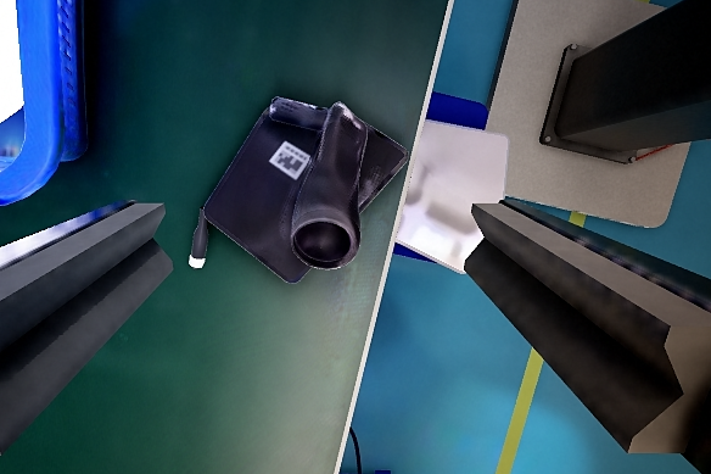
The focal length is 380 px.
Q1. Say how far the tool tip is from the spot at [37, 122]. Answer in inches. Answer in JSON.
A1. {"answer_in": 5.8}

